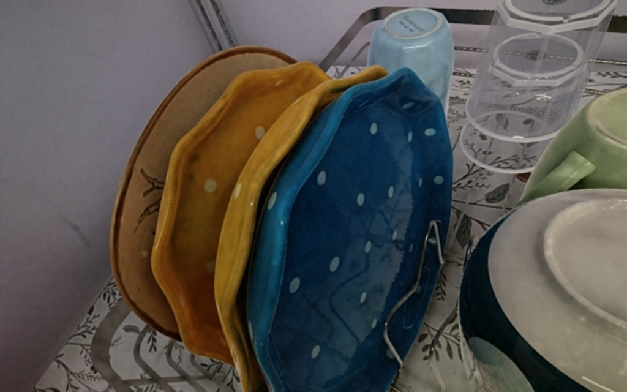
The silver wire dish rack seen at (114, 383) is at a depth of 0.17 m.
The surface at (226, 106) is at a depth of 0.16 m.
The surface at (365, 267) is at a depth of 0.19 m.
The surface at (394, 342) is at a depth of 0.23 m.
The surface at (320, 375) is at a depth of 0.17 m.
